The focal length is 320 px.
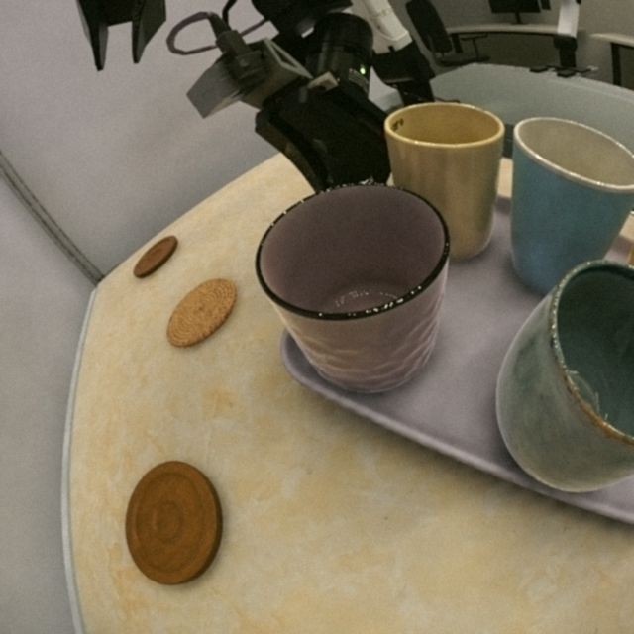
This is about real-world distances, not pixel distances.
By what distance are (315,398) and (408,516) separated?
0.114 meters

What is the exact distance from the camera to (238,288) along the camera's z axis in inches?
15.11

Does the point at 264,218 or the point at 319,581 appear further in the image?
the point at 264,218

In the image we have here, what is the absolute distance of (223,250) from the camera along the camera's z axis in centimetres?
46.7

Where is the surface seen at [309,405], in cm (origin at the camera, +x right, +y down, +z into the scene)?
(-0.6, 6.9, 24.4)

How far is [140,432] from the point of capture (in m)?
0.296

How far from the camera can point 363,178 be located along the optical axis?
180 mm

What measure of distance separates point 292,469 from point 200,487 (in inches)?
3.03

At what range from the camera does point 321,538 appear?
0.175 metres

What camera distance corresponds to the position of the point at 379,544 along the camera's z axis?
160 millimetres

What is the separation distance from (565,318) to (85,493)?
0.469 meters

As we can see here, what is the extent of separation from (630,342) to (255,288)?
1.157 feet

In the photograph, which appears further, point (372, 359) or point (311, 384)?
point (311, 384)

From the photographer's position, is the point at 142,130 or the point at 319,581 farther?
the point at 142,130

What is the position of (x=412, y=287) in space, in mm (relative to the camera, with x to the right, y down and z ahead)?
(62, -19, 203)

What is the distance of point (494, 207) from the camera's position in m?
0.197

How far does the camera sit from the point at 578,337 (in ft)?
0.477
